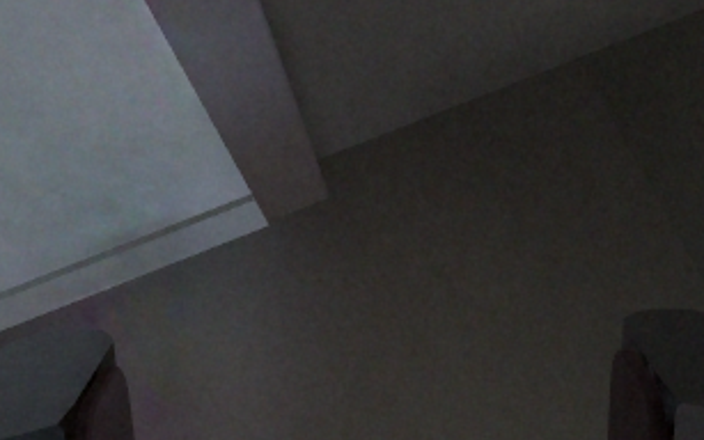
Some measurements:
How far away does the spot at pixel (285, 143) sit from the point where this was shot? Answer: 0.958 meters
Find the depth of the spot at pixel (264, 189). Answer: 1.033 meters
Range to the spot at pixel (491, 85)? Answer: 1.136 meters
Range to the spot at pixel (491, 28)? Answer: 1.016 meters
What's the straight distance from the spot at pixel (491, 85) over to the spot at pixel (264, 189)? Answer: 0.346 meters
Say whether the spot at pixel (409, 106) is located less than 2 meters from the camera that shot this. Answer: Yep
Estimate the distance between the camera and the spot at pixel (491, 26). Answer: 1.012 meters
